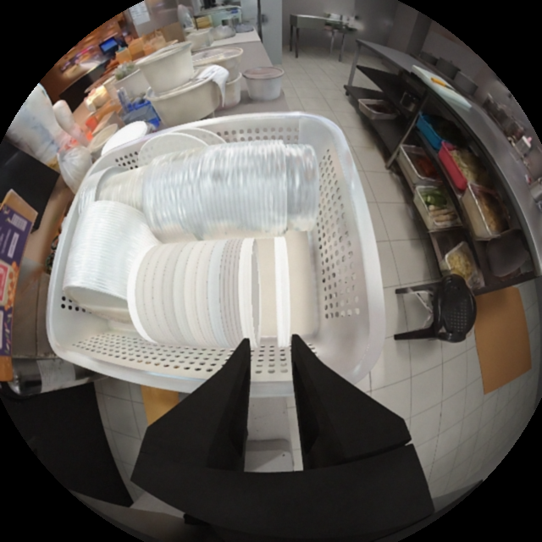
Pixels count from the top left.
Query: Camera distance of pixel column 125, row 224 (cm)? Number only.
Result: 19.8
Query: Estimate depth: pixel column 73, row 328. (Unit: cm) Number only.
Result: 20.4
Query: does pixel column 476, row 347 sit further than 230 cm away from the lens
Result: Nope.
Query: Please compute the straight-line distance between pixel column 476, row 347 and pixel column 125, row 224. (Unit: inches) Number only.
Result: 81.8
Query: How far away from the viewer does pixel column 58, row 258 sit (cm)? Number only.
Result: 19.3
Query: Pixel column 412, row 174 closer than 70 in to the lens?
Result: Yep.
